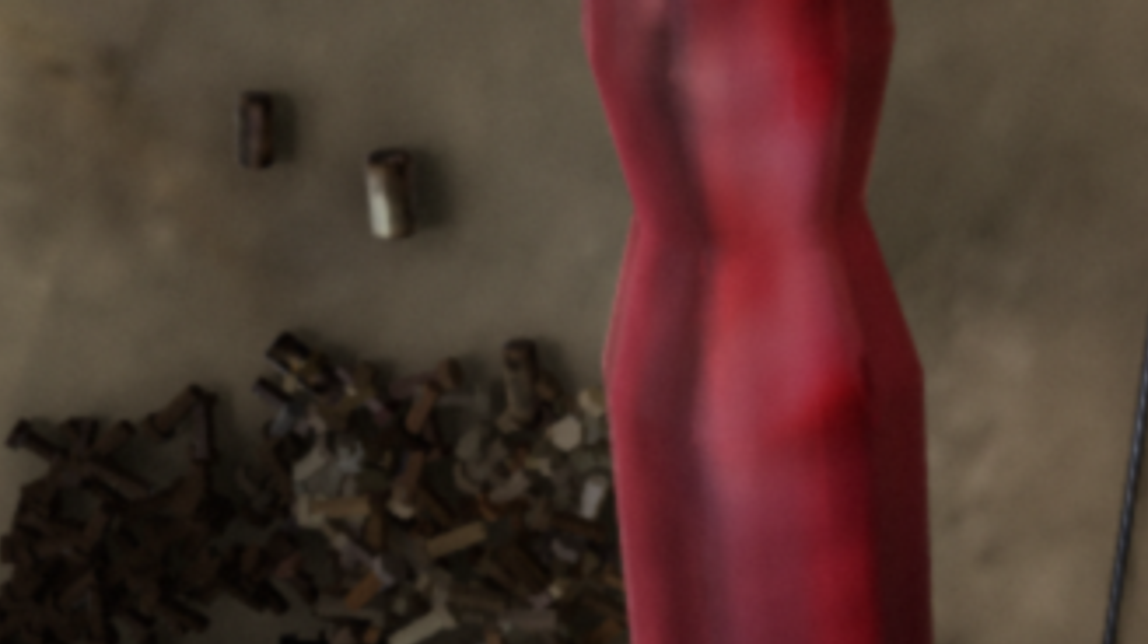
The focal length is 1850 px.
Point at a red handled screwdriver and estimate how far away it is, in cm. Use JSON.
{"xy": [799, 593], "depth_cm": 13.0}
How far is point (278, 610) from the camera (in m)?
0.325
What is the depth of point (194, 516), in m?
0.313
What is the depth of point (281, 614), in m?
0.326
